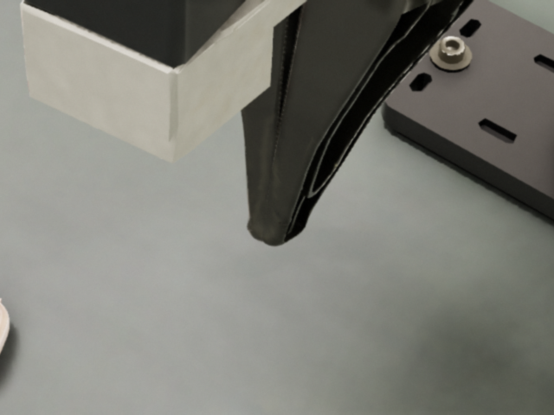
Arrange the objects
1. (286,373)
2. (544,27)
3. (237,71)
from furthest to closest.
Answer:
(544,27) → (286,373) → (237,71)

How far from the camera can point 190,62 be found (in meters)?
0.23

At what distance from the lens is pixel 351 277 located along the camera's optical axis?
1.747ft

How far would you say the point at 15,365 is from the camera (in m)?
0.51

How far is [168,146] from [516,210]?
33.4 centimetres

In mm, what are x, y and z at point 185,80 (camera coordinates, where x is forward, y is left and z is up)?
(227, 14, 19)

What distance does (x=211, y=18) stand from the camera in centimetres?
22.5

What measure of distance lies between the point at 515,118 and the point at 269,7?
1.098ft

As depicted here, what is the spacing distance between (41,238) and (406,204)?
0.428 feet

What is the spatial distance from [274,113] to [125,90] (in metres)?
0.09

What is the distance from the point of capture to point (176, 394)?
502mm

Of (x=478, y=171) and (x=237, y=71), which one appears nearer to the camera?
(x=237, y=71)

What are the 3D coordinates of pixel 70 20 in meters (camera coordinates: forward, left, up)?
(0.228, 0.031, 0.028)

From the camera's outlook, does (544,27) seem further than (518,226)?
Yes

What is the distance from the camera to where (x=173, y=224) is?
1.784 ft

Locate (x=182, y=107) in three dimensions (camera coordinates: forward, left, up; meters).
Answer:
(0.230, 0.014, 0.015)

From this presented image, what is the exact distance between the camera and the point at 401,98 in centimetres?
56.3

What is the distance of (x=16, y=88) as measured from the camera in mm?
579

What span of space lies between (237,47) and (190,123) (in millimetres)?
14

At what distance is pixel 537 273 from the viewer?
0.54 metres

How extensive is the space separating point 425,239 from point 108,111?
0.32 meters

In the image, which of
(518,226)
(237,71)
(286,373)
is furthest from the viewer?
(518,226)
